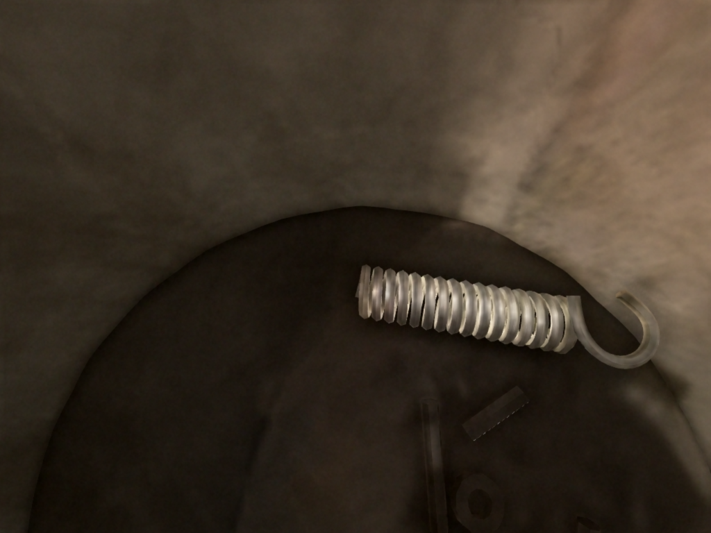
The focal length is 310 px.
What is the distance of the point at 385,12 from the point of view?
40mm

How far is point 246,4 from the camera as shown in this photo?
0.123ft

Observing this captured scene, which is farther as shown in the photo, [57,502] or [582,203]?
[57,502]

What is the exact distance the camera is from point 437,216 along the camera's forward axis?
0.083m

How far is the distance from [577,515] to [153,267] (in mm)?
121

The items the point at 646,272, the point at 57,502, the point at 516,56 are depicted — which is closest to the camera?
the point at 516,56

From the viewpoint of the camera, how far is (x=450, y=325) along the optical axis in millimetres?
68

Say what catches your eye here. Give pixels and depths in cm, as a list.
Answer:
- tension spring (466, 317): 6.7 cm

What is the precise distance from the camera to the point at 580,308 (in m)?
0.063

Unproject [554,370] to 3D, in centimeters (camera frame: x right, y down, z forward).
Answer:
(4.9, 2.6, 7.7)

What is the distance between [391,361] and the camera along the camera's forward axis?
80 mm

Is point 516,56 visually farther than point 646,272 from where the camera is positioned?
No

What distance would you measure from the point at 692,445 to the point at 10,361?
154 mm

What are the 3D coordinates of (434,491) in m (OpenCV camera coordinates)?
(0.018, 0.053, 0.073)

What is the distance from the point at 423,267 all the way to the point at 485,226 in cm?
1.9

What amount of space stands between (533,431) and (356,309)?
0.053 metres

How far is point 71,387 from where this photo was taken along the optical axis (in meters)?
0.088

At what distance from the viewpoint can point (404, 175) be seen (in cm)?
7.1
